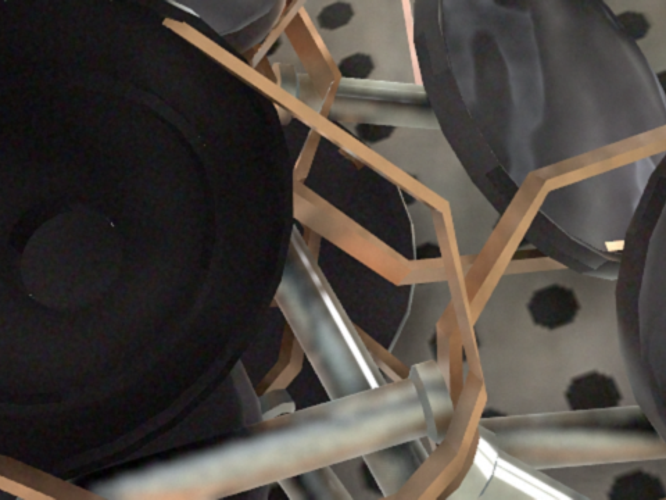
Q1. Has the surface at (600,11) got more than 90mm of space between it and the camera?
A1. yes

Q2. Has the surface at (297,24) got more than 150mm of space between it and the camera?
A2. yes

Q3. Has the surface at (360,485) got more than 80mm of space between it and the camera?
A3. yes

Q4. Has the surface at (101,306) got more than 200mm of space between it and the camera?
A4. no

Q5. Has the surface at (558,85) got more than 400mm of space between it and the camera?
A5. no

